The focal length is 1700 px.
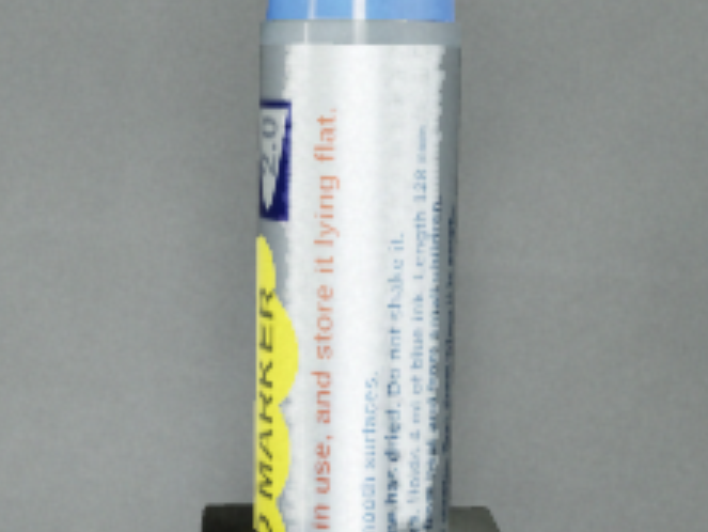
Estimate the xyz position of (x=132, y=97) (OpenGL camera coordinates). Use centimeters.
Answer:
(-2.6, 2.0, -19.9)

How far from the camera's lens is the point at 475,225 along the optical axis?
0.665ft

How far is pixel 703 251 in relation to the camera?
0.671ft

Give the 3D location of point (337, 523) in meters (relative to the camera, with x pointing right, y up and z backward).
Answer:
(-0.001, -0.022, -0.147)

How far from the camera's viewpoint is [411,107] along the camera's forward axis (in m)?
0.144

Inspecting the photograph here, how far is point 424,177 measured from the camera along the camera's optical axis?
0.479 ft

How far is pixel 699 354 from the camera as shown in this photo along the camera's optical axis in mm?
206

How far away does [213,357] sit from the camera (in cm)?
20.3

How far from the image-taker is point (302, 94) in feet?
0.474

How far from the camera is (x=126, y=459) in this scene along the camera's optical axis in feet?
0.667

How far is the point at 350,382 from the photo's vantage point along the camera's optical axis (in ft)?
0.479
